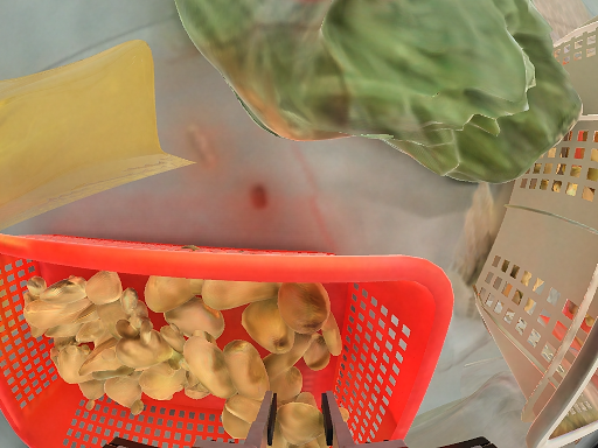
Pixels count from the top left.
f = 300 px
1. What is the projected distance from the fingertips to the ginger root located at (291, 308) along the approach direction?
1.0 centimeters
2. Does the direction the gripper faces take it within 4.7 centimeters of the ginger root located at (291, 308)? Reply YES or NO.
NO
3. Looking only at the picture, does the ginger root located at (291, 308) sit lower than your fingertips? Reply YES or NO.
NO
